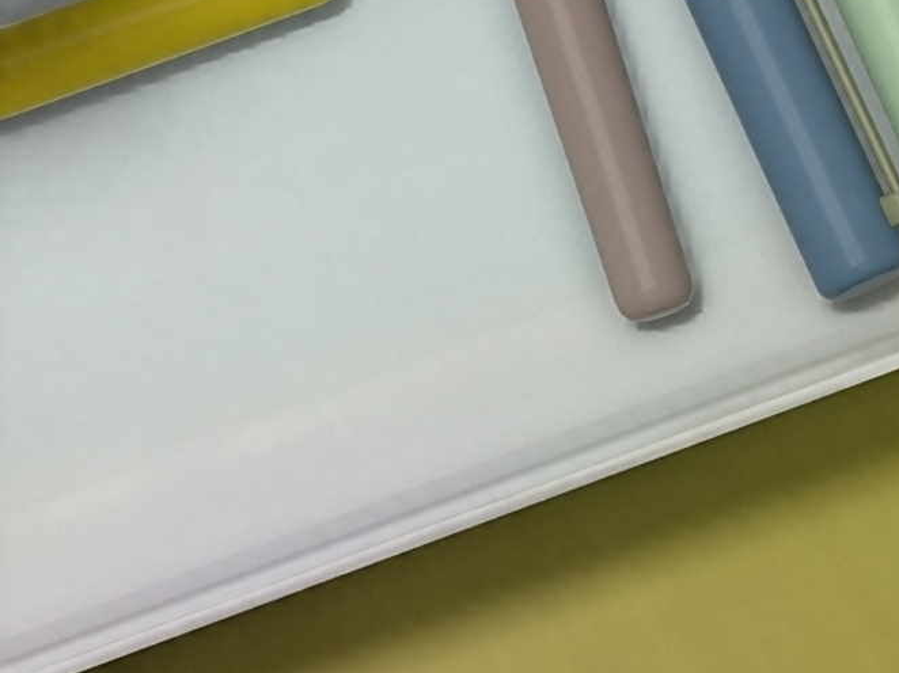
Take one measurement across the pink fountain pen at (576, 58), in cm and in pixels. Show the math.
True size ≈ 1.2 cm
Opposite edges: (537, 72), (618, 45)
Apparent size = √((618 - 537)² + (72 - 45)²) = 85 px
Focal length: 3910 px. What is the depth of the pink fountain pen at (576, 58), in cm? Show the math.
Depth = focal length × true size / apparent size = 3910 × 1.2 / 85 = 55.2 cm
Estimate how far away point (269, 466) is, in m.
0.565
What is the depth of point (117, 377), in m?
0.568
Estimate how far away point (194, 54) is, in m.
0.577
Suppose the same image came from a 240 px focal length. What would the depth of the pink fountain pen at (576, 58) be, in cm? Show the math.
Depth = focal length × true size / apparent size = 240 × 1.2 / 85 = 3.4 cm
